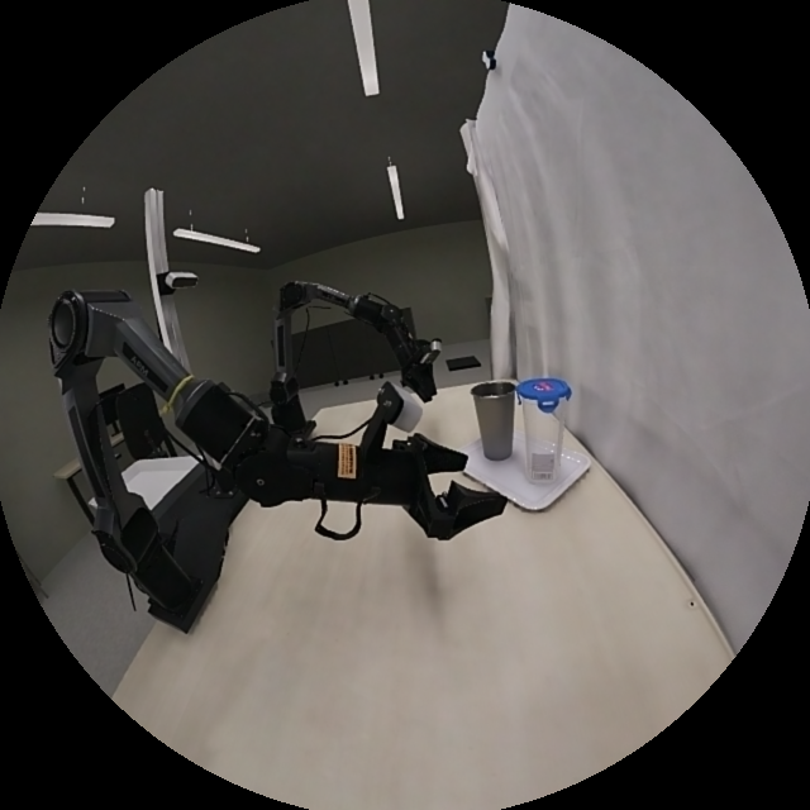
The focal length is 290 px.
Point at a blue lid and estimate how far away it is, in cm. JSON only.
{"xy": [556, 390], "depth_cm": 39.7}
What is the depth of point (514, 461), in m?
0.542
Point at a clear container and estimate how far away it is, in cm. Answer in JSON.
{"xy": [542, 452], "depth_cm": 42.8}
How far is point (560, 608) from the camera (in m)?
0.238
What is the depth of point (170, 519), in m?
0.492
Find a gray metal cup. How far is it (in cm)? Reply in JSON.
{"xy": [491, 418], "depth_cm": 51.5}
